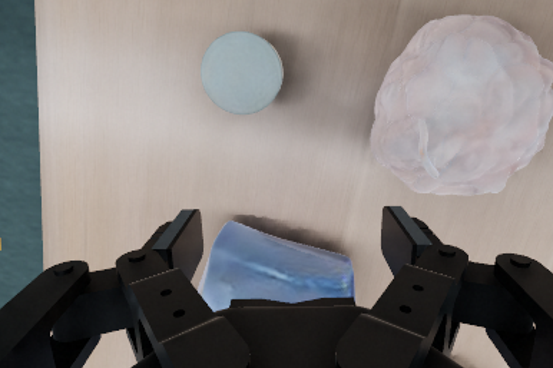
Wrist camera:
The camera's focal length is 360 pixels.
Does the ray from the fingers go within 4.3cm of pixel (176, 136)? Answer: Nope
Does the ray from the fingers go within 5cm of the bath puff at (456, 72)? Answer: Nope
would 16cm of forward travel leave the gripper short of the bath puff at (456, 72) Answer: Nope
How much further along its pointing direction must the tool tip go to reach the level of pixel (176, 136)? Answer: Roughly 145mm ahead of the tips.
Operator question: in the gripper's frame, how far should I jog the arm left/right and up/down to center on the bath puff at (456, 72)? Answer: Move 96mm right and 64mm up.
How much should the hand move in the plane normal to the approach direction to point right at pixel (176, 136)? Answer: Go 93mm left and 12mm up.
